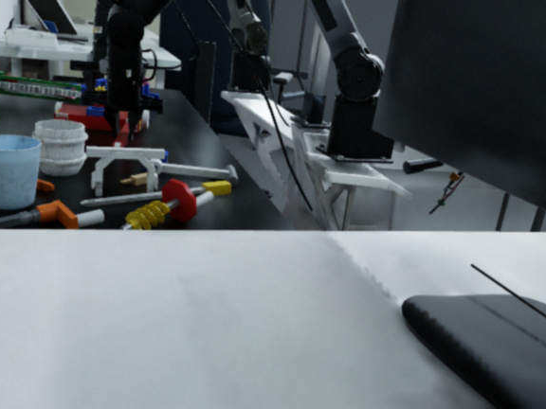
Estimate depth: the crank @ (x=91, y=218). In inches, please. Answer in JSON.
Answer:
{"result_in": 25.2}
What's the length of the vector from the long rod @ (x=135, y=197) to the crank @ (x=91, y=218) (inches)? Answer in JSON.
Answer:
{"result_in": 4.5}
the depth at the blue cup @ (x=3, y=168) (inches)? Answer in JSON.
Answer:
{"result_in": 25.2}
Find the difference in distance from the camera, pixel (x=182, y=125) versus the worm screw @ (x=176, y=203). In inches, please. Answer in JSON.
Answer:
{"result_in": 22.2}
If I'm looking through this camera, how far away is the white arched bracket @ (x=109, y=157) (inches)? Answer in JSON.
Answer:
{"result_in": 29.0}
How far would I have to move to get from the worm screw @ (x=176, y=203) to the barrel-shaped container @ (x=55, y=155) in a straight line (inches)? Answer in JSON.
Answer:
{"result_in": 9.3}
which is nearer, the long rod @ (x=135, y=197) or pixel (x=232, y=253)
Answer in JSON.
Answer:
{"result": "pixel (x=232, y=253)"}
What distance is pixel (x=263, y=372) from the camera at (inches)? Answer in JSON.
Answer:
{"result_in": 14.0}
